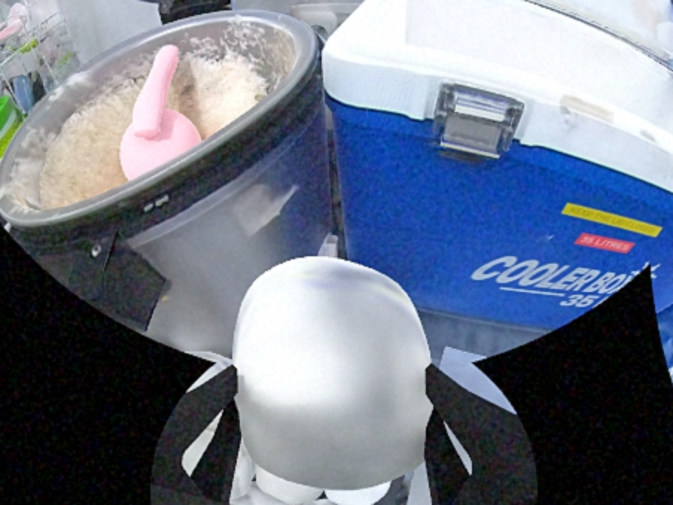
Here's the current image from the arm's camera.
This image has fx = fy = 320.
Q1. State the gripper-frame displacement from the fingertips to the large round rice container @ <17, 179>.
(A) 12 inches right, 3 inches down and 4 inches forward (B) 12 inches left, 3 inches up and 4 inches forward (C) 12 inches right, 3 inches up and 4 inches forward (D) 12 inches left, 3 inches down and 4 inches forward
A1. B

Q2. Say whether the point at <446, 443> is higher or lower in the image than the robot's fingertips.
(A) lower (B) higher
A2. A

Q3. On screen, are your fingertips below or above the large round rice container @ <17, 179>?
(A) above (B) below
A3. B

